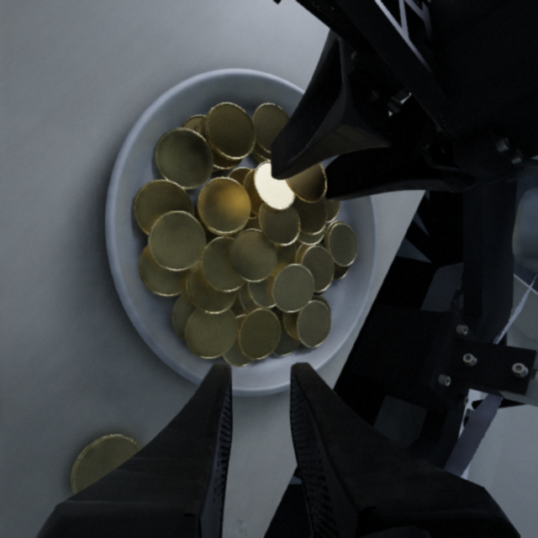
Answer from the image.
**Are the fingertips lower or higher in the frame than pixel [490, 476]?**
Higher

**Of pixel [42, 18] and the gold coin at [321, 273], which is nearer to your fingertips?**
The gold coin at [321, 273]

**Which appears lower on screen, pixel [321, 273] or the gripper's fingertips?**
The gripper's fingertips

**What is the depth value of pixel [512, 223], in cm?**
Approximately 42.0 centimeters

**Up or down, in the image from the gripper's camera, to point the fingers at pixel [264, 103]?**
Up

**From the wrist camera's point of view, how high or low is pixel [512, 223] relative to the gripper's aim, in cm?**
0.2 centimeters up

